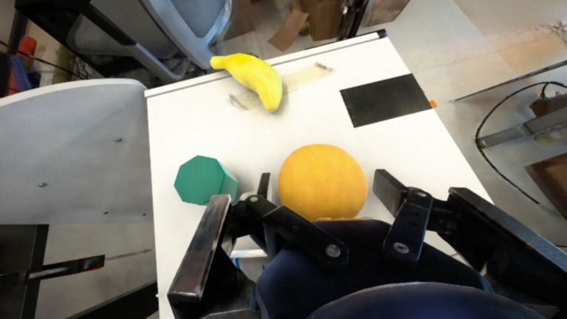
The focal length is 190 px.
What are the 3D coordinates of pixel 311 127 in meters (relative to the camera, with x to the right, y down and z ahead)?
(0.030, -0.034, 0.197)

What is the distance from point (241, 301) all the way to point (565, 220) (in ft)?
5.34

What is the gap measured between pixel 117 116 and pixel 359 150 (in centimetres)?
28.0

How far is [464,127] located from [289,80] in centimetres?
134.2

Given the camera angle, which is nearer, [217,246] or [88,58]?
[217,246]

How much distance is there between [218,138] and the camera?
197mm

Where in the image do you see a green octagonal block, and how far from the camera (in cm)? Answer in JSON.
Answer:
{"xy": [212, 182], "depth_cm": 14.2}

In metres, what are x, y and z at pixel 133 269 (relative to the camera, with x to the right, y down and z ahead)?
(-0.721, 0.529, 0.909)

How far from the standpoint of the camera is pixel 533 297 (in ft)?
0.21

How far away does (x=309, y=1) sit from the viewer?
119.9 cm

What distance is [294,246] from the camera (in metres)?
0.08

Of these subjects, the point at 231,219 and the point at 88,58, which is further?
the point at 88,58

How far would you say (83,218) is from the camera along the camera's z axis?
0.33m

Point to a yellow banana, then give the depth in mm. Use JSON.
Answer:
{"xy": [241, 66], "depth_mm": 190}

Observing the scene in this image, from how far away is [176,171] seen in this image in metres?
0.19

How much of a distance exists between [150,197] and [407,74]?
1.625 feet

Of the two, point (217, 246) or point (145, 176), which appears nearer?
point (217, 246)

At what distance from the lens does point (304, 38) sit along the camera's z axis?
1.33 m

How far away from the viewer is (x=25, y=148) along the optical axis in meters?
0.19
